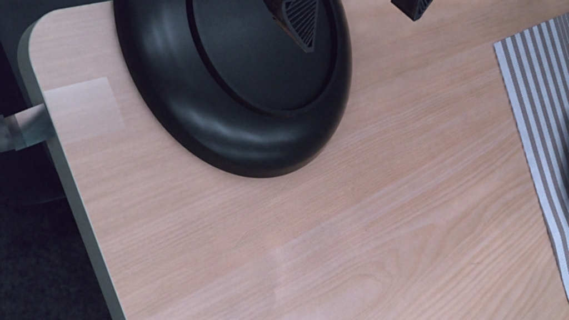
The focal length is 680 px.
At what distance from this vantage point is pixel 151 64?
0.413m

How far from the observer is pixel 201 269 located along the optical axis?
1.417ft

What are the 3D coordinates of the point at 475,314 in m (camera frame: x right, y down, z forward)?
(0.175, 0.141, 0.624)

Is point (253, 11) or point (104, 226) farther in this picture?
point (253, 11)

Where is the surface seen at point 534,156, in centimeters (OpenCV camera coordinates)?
(26.9, -0.4, 73.6)

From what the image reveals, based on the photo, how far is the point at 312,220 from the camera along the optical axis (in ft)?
1.649

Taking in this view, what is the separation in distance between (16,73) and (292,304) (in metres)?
0.399

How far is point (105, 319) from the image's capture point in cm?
98.9

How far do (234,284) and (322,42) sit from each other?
0.614 feet

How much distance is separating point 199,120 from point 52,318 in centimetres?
62.3

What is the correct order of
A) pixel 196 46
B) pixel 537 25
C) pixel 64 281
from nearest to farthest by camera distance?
pixel 196 46 → pixel 537 25 → pixel 64 281

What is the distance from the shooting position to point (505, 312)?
657mm

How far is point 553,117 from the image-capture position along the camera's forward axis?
2.555ft

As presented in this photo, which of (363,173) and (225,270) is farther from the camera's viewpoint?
(363,173)

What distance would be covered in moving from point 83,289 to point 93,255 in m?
0.617

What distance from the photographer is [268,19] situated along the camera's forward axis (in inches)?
18.52

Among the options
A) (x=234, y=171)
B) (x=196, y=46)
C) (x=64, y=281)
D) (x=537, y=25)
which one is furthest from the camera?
(x=64, y=281)

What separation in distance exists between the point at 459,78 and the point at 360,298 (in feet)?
0.843

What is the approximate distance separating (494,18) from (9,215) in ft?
2.175

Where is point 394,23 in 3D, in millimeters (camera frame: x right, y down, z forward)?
(98, -121, 606)

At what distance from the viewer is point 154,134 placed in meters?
0.423

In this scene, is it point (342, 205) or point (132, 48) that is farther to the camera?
point (342, 205)

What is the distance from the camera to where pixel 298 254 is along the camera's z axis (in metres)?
0.489
